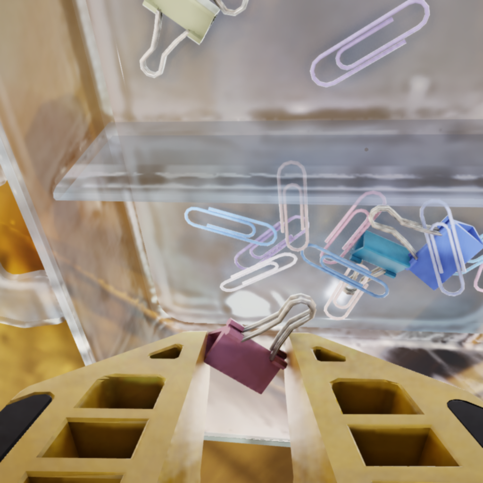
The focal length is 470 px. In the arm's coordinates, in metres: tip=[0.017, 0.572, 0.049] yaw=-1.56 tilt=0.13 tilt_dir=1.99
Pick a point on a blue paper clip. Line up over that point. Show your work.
Blue paper clip: pixel (275, 231)
Spot straight below the gripper: (264, 225)
Offset right in the picture: about 0.003 m
Offset up in the picture: about -0.001 m
Picture right, in the arm's axes = (cos(yaw), sin(yaw)) = (cos(-1.56), sin(-1.56)) = (0.011, -1.000)
Picture up, in the arm's axes = (-sin(yaw), cos(yaw)) = (1.000, 0.011)
Move = offset right * picture right + offset up * picture up = 0.003 * (0.011, -1.000) + (-0.001) * (1.000, 0.011) = (-0.001, -0.003) m
Goal = tip + move = (0.017, 0.572) + (-0.001, -0.003) = (0.016, 0.569) m
Distance to move = sqrt((-0.001)^2 + (-0.003)^2) = 0.003 m
Lined up already (within 0.02 m)? 0.003 < 0.02, so yes
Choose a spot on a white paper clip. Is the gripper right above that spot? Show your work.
White paper clip: pixel (254, 267)
Spot straight below the gripper: (264, 225)
Offset right in the picture: about -0.002 m
Offset up in the picture: about -0.015 m
Picture right, in the arm's axes = (cos(yaw), sin(yaw)) = (cos(-1.56), sin(-1.56)) = (0.011, -1.000)
Picture up, in the arm's axes = (-sin(yaw), cos(yaw)) = (1.000, 0.011)
Move = offset right * picture right + offset up * picture up = -0.002 * (0.011, -1.000) + (-0.015) * (1.000, 0.011) = (-0.015, 0.002) m
Goal = tip + move = (0.017, 0.572) + (-0.015, 0.002) = (0.002, 0.574) m
Distance to move = sqrt((-0.015)^2 + 0.002^2) = 0.015 m
Lined up (within 0.02 m)? 0.015 < 0.02, so yes
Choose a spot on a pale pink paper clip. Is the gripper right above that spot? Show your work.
Pale pink paper clip: pixel (305, 216)
Spot straight below the gripper: (264, 225)
Offset right in the picture: about 0.012 m
Offset up in the picture: about 0.004 m
Picture right, in the arm's axes = (cos(yaw), sin(yaw)) = (cos(-1.56), sin(-1.56)) = (0.011, -1.000)
Picture up, in the arm's axes = (-sin(yaw), cos(yaw)) = (1.000, 0.011)
Move = offset right * picture right + offset up * picture up = 0.012 * (0.011, -1.000) + 0.004 * (1.000, 0.011) = (0.004, -0.012) m
Goal = tip + move = (0.017, 0.572) + (0.004, -0.012) = (0.021, 0.560) m
Distance to move = sqrt(0.004^2 + (-0.012)^2) = 0.013 m
Lined up (within 0.02 m)? 0.013 < 0.02, so yes
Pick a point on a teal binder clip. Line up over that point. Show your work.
Teal binder clip: pixel (369, 248)
Spot straight below the gripper: (264, 225)
Offset right in the picture: about 0.030 m
Offset up in the picture: about -0.002 m
Picture right, in the arm's axes = (cos(yaw), sin(yaw)) = (cos(-1.56), sin(-1.56)) = (0.011, -1.000)
Picture up, in the arm's axes = (-sin(yaw), cos(yaw)) = (1.000, 0.011)
Move = offset right * picture right + offset up * picture up = 0.030 * (0.011, -1.000) + (-0.002) * (1.000, 0.011) = (-0.002, -0.030) m
Goal = tip + move = (0.017, 0.572) + (-0.002, -0.030) = (0.015, 0.542) m
Distance to move = sqrt((-0.002)^2 + (-0.030)^2) = 0.030 m
Lined up already (within 0.02 m)? 0.030 >= 0.02, so no
